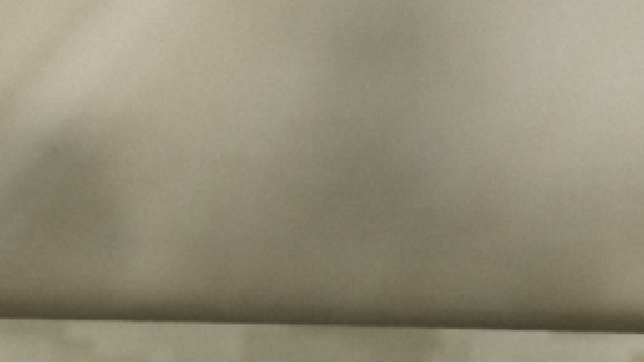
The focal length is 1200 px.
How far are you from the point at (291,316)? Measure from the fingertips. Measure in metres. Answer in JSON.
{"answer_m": 0.061}
